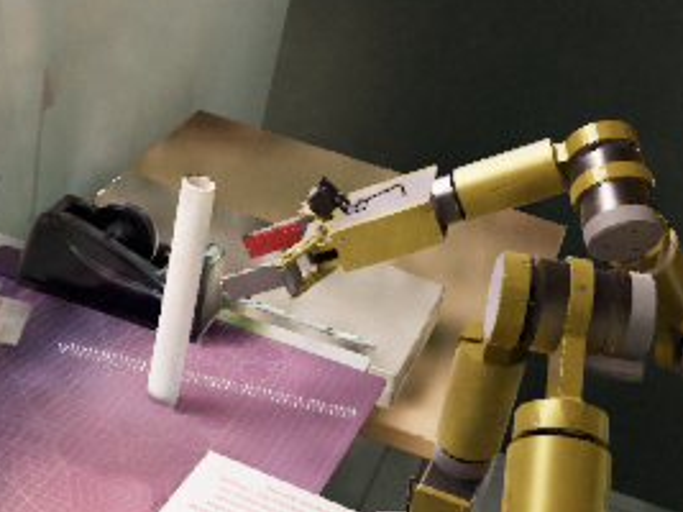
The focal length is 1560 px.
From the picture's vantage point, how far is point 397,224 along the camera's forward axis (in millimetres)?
1338

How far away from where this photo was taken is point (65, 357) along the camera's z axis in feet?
4.959

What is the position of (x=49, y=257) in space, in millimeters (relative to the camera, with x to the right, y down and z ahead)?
(-300, 1, 1598)

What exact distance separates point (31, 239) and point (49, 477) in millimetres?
346

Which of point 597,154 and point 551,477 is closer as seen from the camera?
point 551,477

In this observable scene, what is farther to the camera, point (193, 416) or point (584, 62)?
point (584, 62)

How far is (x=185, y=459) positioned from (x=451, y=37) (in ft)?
4.866

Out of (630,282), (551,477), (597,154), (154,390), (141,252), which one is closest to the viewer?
(551,477)

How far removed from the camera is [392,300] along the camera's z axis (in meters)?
1.847

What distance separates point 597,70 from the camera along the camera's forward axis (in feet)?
8.824

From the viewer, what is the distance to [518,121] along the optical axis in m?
2.757

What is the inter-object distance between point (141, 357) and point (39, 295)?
0.143m

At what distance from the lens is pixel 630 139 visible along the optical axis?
131.2cm

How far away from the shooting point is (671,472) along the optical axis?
2.929m

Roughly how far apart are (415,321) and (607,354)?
797 mm

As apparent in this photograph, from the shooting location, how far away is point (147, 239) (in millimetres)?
1603

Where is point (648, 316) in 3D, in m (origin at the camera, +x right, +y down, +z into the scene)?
(0.199, 0.039, 1.013)
